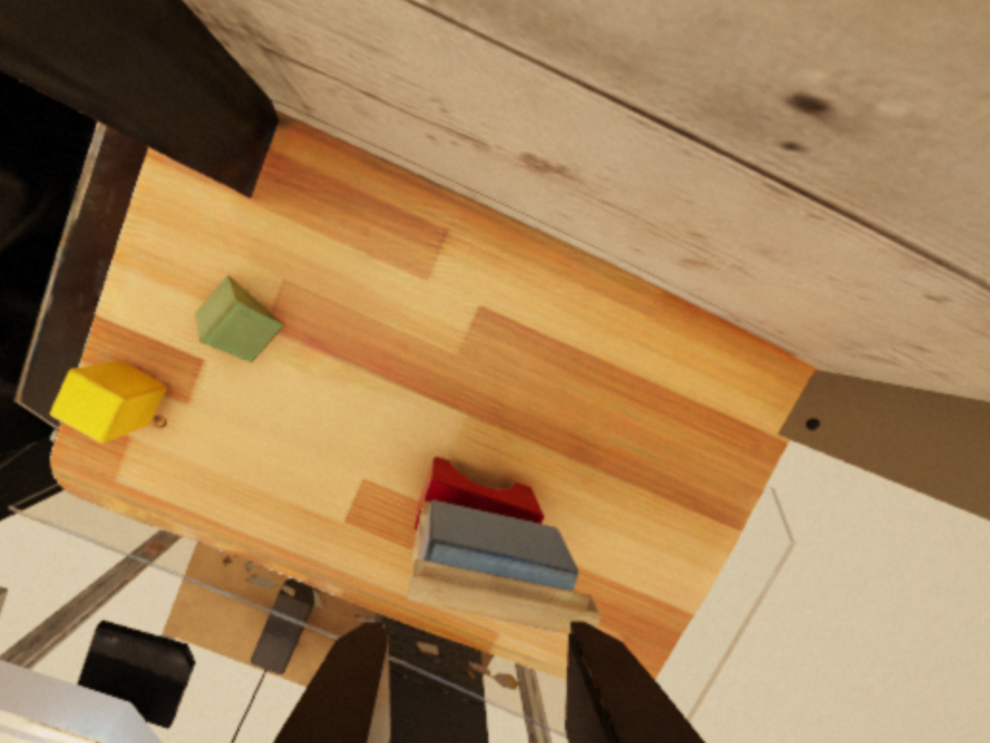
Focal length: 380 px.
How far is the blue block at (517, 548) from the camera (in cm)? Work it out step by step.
Real span ≈ 6.2 cm
Edges: (423, 529), (574, 560)
Apparent span = sqrt((574 - 423)^2 + (560 - 529)^2) = 154 px
Distance = focal length * real span / apparent span = 380 * 6.2 / 154 = 15.3 cm
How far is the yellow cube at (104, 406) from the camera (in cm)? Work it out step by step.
Real span ≈ 4.0 cm
Edges: (90, 436), (126, 364)
Apparent span = sqrt((126 - 90)^2 + (436 - 364)^2) = 80 px
Distance = focal length * real span / apparent span = 380 * 4.0 / 80 = 19.0 cm
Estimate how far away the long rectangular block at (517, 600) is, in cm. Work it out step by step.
Real span ≈ 6.9 cm
Edges: (409, 579), (598, 617)
Apparent span = sqrt((598 - 409)^2 + (617 - 579)^2) = 193 px
Distance = focal length * real span / apparent span = 380 * 6.9 / 193 = 13.6 cm
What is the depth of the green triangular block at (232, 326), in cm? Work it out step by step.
Real span ≈ 3.2 cm
Edges: (213, 348), (256, 300)
Apparent span = sqrt((256 - 213)^2 + (348 - 300)^2) = 64 px
Distance = focal length * real span / apparent span = 380 * 3.2 / 64 = 19.0 cm
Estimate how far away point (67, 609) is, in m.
0.363
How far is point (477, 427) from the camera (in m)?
0.216
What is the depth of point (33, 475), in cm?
37.6
